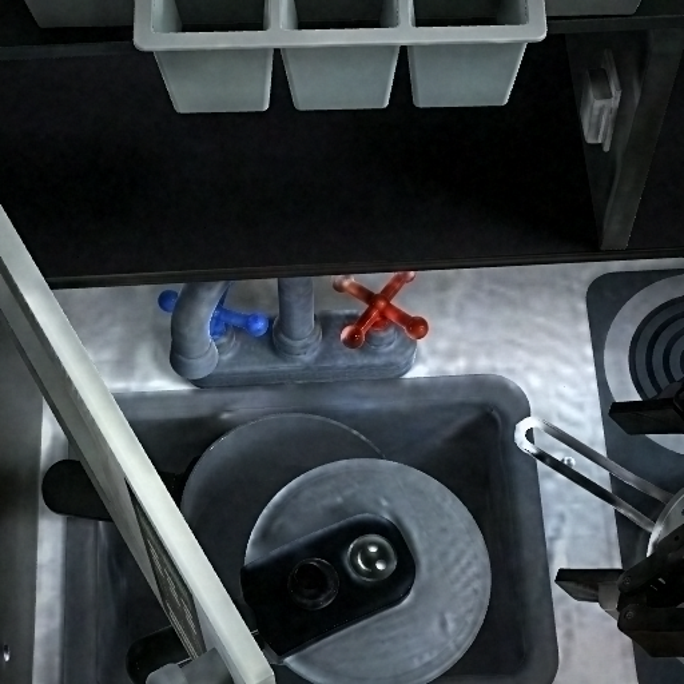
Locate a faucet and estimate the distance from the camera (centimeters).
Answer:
(199, 356), 86.5 centimeters

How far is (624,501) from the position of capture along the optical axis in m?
0.93

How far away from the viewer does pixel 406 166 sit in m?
0.81

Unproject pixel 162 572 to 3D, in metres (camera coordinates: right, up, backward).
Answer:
(-0.063, -0.081, -0.629)

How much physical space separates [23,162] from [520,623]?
0.35 metres

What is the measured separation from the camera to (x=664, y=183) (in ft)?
2.64

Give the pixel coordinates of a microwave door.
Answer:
(147, 504)

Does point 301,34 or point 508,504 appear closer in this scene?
point 301,34

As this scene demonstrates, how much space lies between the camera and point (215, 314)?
0.94 m

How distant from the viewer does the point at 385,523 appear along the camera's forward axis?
913mm

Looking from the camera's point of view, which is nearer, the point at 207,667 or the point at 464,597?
the point at 207,667

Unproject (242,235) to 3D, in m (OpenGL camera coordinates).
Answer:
(-0.044, 0.047, -0.794)

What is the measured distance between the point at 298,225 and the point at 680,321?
0.30m

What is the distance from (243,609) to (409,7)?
0.41 m

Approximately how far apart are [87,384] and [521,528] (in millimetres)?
404

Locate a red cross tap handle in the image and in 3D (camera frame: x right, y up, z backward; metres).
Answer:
(377, 315), at (0.019, 0.014, -0.945)

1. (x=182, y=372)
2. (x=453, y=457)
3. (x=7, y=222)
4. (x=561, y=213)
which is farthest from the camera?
(x=453, y=457)

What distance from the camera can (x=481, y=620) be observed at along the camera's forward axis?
91.2 centimetres

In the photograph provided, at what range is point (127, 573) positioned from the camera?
1.01m

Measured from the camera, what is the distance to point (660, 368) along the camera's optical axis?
0.99m
